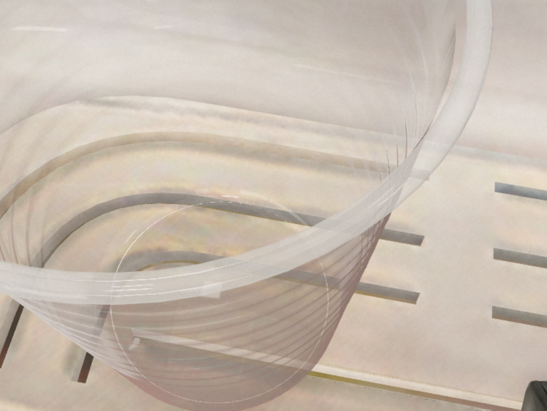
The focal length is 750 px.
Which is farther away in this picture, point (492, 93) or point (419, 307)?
point (492, 93)

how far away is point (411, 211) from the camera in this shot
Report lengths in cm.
15.4

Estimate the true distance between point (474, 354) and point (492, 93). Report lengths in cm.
6.3

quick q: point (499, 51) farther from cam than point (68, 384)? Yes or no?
yes

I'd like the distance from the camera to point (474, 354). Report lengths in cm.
13.9

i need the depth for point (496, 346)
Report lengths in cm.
14.0

